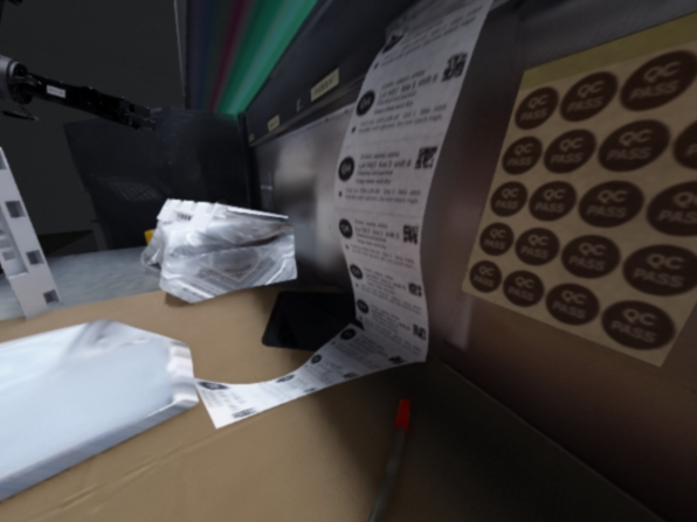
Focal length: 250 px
Hey, which is nearer the camera, the white housing @ (x=23, y=246) or the white label strip @ (x=390, y=277)? Answer: The white label strip.
Hey, which is nearer the camera, point (x=365, y=332) or point (x=364, y=210)? Answer: Point (x=364, y=210).
Hey, which is nearer the camera, point (x=427, y=41) or point (x=204, y=402)? Answer: Point (x=427, y=41).
how far is it the white label strip @ (x=390, y=277) to the white housing @ (x=23, y=246)
No need to be exact. Answer: 48 cm.
Give me the depth of point (x=104, y=387). No need to be exact. Answer: 20 cm.
I'd like the distance from the camera to point (x=353, y=145). No need to be exact. Answer: 20 cm.
